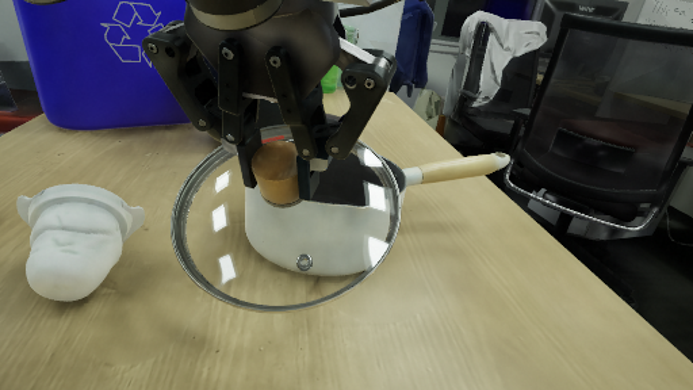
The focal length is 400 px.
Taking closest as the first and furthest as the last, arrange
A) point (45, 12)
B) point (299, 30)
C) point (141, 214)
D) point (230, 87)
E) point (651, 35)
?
point (299, 30) → point (230, 87) → point (141, 214) → point (45, 12) → point (651, 35)

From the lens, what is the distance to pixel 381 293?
1.201 feet

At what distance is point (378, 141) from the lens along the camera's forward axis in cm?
77.0

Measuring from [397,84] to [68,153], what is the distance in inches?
66.48

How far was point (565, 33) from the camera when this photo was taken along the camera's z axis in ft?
4.590

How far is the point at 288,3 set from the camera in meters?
0.163

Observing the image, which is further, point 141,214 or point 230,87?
point 141,214

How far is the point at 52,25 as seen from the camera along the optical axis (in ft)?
1.719

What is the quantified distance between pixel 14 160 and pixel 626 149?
1723 mm

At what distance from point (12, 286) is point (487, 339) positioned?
0.382m

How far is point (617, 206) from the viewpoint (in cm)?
155.4

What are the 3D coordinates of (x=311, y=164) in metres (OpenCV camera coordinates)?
(-0.021, -0.019, 0.245)

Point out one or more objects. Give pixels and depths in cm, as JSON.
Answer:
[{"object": "white pot", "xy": [482, 168], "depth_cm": 47.3}]

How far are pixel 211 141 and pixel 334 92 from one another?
53.6 cm

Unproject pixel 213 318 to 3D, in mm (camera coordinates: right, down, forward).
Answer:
(-104, 96, 310)

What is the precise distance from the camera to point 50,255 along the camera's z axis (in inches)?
11.05

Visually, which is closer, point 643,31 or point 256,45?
point 256,45

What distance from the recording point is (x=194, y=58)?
0.769ft
